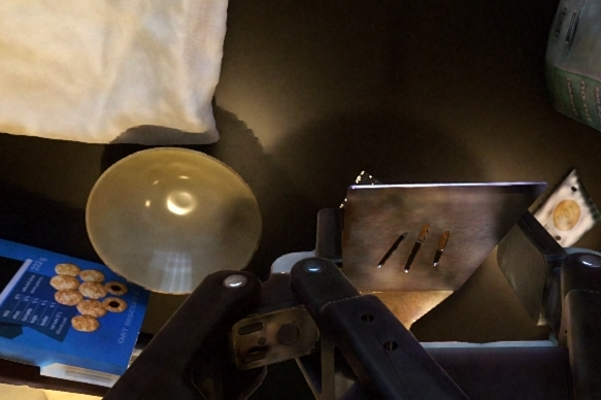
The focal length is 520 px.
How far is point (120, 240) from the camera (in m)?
0.533
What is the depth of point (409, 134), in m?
0.566
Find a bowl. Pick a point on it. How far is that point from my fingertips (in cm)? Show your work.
Where the fingertips would meet: at (417, 227), depth ≈ 17.6 cm
Bowl: at (172, 231), depth ≈ 56.8 cm
Forward = object depth - fingertip depth = 56.8 - 17.6 = 39.2 cm
Right of the fingertips ≈ -21.0 cm
Down from the fingertips ≈ 2.7 cm
Distance = sqrt(forward^2 + right^2 + down^2) = sqrt(39.2^2 + (-21.0)^2 + 2.7^2) = 44.6 cm
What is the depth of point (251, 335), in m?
0.117
